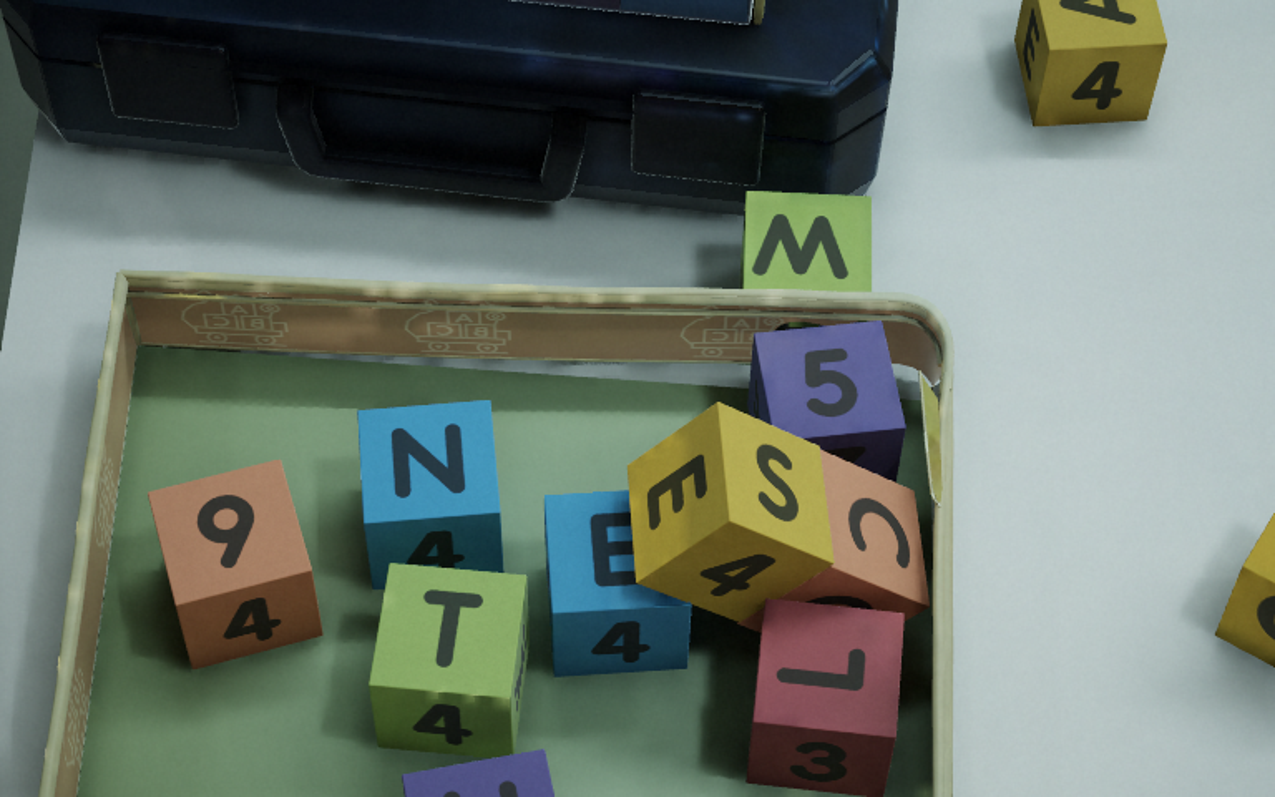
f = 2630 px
Do you know how wide the yellow block at <736, 523> is? Roughly is fine. Reply in plain English.

Best guess: 7 centimetres.

Planning a pinch grasp on the green letter block at <830, 253>: how wide is it? Roughly is fine. Reply in plain English.

5 centimetres or so.

